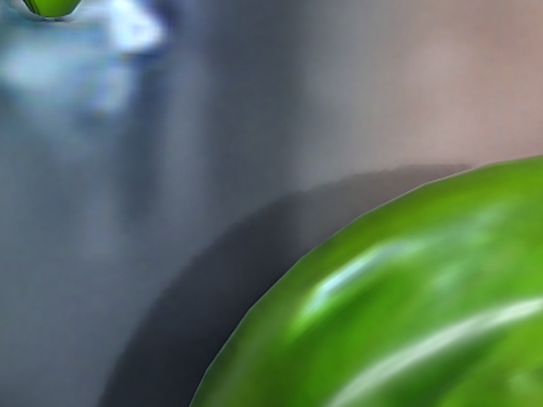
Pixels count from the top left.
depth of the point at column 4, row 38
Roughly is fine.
about 0.17 m
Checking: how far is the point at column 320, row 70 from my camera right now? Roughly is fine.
about 0.18 m
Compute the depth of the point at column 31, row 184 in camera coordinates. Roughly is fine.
about 0.17 m
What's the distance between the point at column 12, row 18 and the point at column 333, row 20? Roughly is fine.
about 0.05 m
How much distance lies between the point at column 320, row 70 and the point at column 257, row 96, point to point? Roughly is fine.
about 0.01 m
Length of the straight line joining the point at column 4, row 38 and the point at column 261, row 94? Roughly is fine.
about 0.04 m
